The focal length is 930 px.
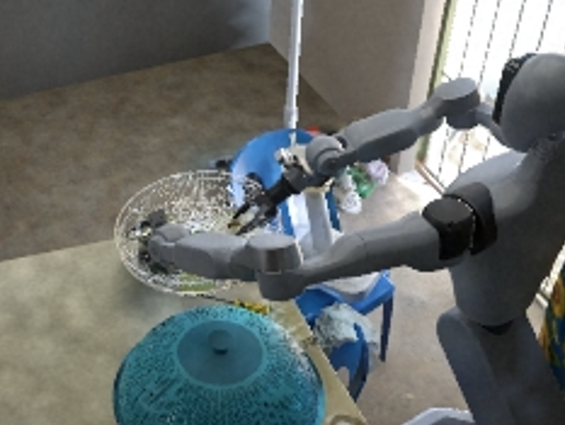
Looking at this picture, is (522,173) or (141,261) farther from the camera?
(141,261)

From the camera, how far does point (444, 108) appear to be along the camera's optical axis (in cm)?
227.1

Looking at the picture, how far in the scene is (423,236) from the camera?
1.804 m

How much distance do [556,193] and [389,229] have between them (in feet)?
1.121

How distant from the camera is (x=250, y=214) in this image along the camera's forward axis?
2.432 metres

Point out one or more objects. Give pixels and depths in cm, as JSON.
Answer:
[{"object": "teal plastic food cover", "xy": [260, 387], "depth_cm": 193.7}]

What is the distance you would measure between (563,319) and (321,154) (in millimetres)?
844

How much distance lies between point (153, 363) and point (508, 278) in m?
0.759

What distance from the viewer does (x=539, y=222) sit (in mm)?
1883

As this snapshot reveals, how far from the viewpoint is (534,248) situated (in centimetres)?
193.8

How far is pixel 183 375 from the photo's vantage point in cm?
193.7

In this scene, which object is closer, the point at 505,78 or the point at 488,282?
the point at 505,78

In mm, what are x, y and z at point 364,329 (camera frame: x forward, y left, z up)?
(2233, -193, -276)

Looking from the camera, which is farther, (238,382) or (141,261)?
(141,261)

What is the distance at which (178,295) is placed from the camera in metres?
2.242

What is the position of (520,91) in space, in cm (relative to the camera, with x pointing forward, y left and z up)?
(178.2, -43.9, 22.6)

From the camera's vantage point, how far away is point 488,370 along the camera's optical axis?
7.011 ft

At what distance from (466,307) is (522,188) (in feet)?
1.169
